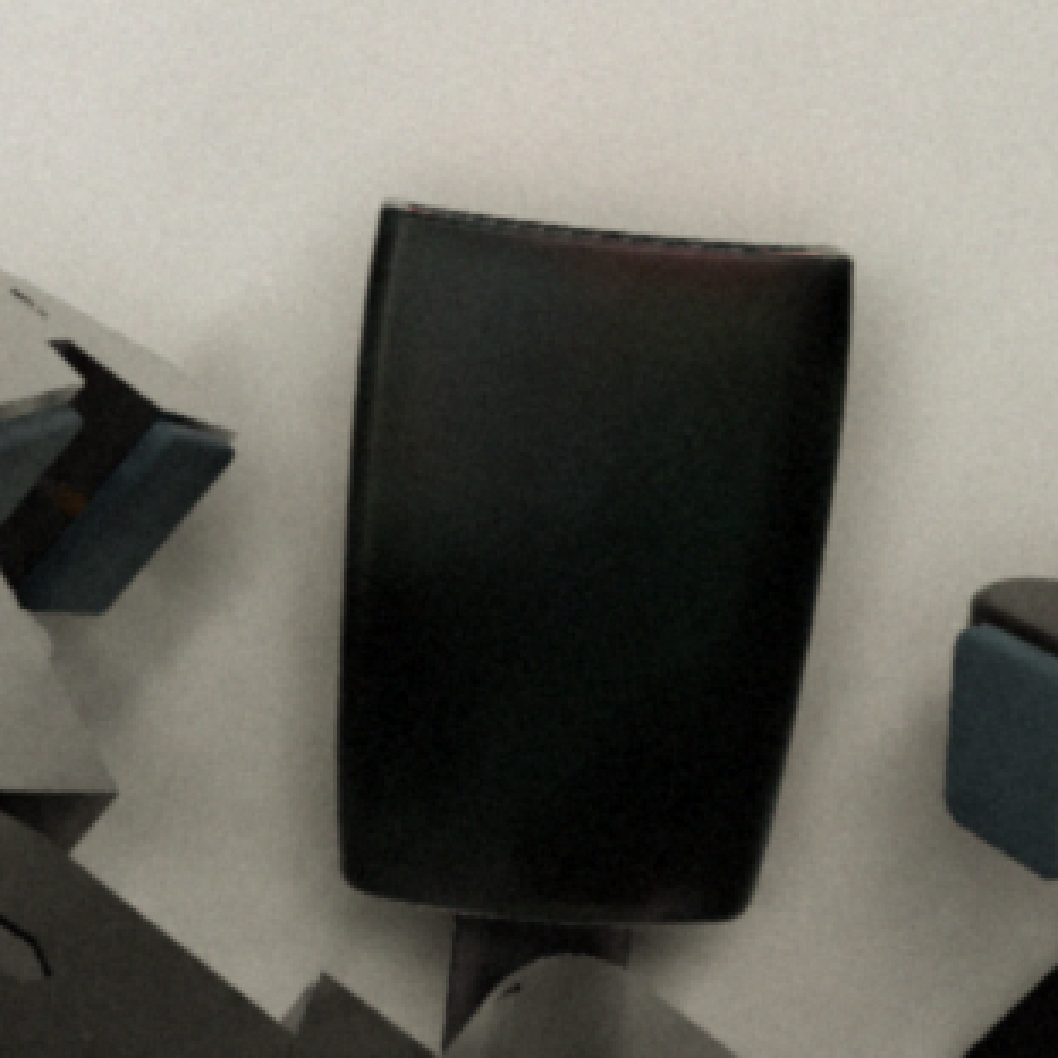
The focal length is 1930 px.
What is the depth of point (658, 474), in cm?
19.3
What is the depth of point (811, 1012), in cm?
23.1
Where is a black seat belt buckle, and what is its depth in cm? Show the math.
Pixel: (600, 709)
Endpoints: (340, 618), (806, 669)
Apparent size = sqrt((806 - 340)^2 + (669 - 618)^2) = 469 px
True size: about 4.8 cm
Depth = focal length * true size / apparent size = 1930 * 4.8 / 469 = 19.8 cm
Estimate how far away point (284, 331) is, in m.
0.222
